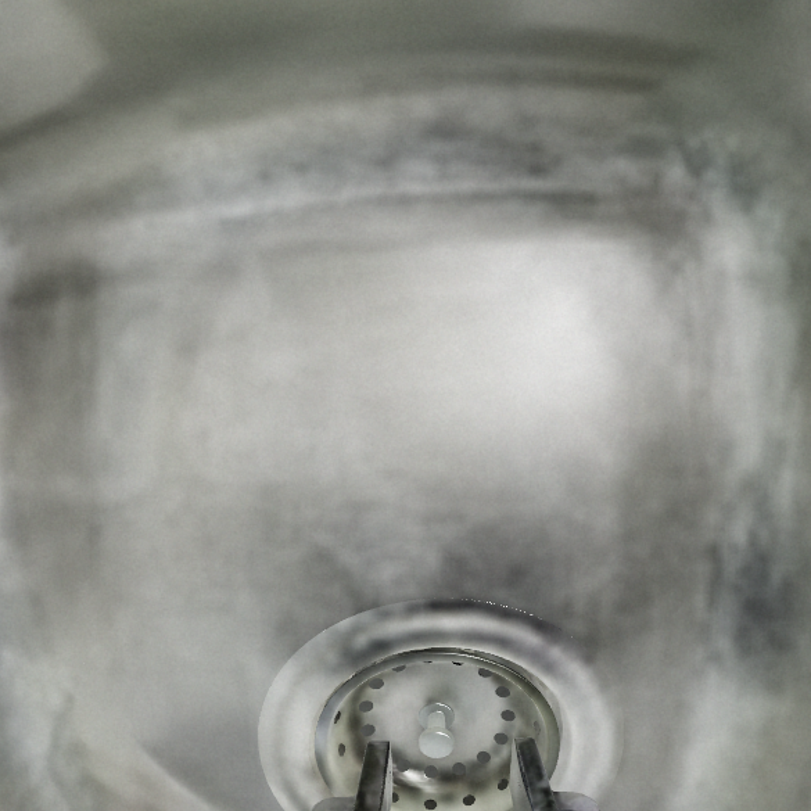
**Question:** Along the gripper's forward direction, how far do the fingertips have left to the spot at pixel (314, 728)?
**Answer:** 0.7 centimetres

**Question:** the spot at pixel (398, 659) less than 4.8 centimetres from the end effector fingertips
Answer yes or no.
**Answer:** yes

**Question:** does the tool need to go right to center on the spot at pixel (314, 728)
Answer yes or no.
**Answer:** no

